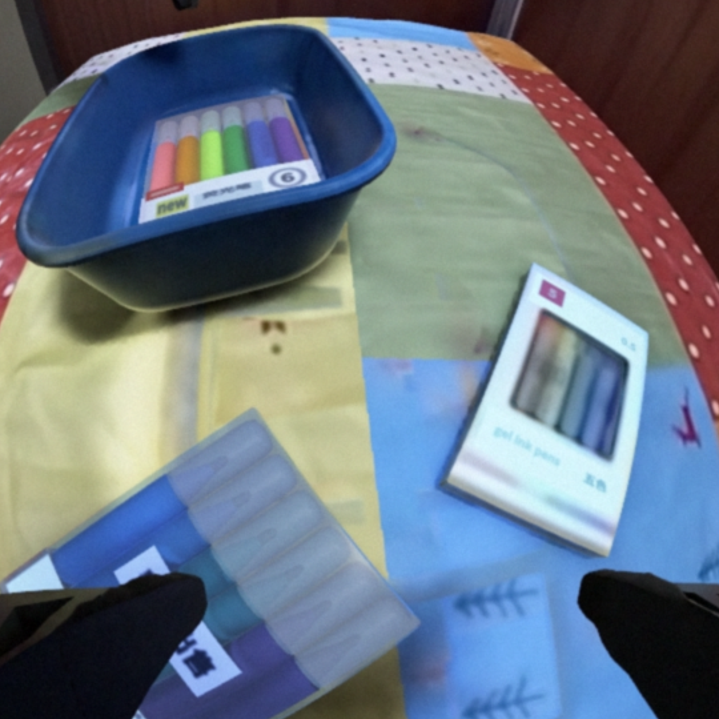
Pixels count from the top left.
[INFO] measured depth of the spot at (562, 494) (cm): 13
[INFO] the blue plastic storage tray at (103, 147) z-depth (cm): 18
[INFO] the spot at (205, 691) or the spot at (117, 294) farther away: spot at (117, 294)
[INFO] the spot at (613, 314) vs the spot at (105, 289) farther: spot at (613, 314)
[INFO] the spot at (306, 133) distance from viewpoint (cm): 23
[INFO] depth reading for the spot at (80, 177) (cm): 15
